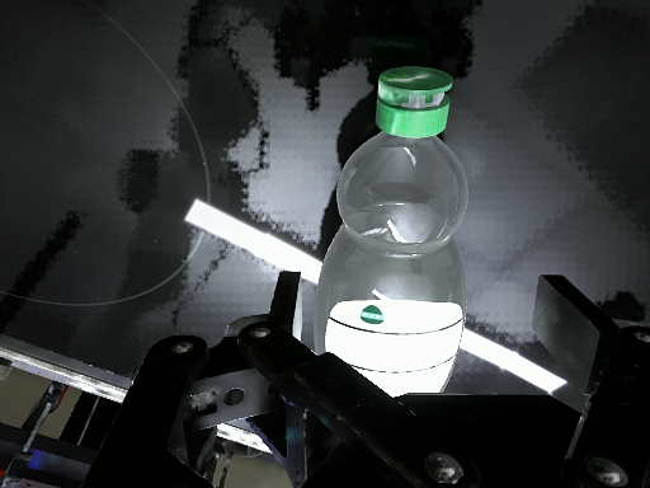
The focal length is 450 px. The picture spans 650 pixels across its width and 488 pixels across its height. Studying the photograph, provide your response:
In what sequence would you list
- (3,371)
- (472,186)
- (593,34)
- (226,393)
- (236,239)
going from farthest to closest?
(3,371)
(236,239)
(472,186)
(593,34)
(226,393)

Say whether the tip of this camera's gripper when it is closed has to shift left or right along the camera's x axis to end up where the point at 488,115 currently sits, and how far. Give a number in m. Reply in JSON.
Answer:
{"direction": "right", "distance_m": 0.046}

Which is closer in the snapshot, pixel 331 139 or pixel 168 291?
pixel 331 139

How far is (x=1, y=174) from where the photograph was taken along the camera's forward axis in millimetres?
246

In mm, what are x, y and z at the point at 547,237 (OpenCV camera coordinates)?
(130, -4, 266)

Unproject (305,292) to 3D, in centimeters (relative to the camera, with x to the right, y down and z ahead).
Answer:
(-1.3, 3.2, 29.6)

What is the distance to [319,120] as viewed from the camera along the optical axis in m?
0.23

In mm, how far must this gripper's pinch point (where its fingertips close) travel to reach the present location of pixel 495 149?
103

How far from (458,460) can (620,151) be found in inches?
8.70

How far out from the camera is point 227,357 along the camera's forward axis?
0.12 metres

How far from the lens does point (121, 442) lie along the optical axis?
0.269ft

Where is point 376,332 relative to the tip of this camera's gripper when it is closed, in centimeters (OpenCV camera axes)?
(-0.6, 3.2, 6.8)

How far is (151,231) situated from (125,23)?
11.3 cm

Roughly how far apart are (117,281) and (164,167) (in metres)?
0.10

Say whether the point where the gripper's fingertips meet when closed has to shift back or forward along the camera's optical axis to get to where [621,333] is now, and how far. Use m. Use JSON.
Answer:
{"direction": "back", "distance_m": 0.057}

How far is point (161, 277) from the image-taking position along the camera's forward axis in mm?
289

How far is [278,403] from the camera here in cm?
11.9

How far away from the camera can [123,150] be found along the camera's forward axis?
236 millimetres

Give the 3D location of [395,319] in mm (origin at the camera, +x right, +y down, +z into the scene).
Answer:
(36, 39, 233)

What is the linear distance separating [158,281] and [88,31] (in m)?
0.15

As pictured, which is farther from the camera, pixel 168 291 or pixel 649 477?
pixel 168 291

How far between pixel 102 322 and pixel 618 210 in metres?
0.33

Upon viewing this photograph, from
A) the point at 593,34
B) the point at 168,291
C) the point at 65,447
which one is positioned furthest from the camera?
the point at 65,447

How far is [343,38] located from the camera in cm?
20.2

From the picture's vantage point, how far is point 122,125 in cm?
22.8

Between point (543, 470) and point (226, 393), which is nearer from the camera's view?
point (543, 470)

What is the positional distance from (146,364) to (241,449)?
73.0 cm
